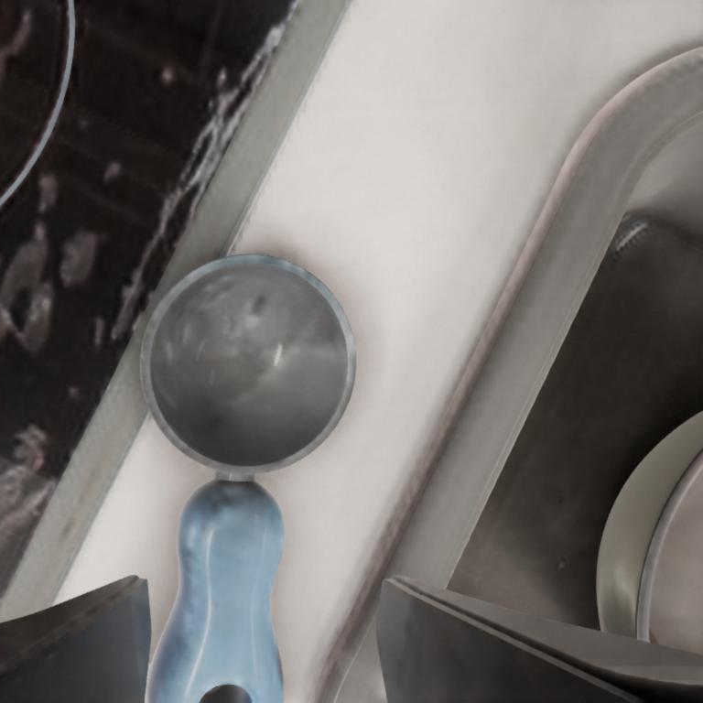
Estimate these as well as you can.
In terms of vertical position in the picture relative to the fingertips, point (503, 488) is further up.
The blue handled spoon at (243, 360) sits 50 mm from the gripper's fingertips.
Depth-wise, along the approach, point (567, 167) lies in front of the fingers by 70 mm.
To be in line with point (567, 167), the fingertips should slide 58 mm right.
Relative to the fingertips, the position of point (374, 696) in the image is lower.
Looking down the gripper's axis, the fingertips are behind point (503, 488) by 87 mm.
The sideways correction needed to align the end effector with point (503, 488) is 68 mm right.
